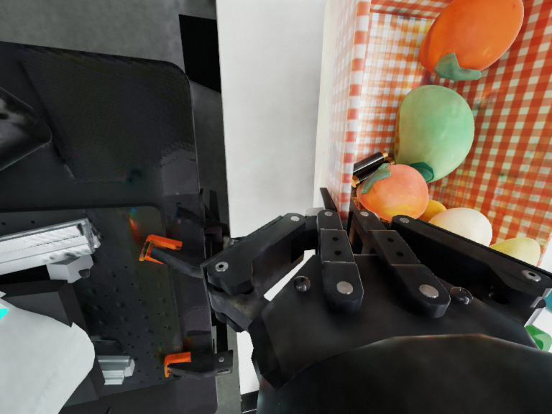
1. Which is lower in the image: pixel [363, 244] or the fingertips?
In the image, pixel [363, 244] appears lower than the fingertips.
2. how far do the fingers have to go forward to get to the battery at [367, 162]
2.5 inches in the pointing direction.
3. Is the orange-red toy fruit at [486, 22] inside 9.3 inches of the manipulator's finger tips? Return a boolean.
true
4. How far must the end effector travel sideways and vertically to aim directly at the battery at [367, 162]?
Move 1.6 inches right and 0.4 inches up.
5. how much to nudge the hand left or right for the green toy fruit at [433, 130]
3.2 inches right to line up with the green toy fruit at [433, 130].
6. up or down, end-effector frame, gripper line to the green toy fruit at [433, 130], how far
The green toy fruit at [433, 130] is 1.7 inches up.
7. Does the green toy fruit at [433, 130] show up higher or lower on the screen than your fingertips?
The green toy fruit at [433, 130] is higher in the 2D image.
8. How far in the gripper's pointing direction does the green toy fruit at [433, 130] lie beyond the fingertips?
I'd say 1.6 inches.
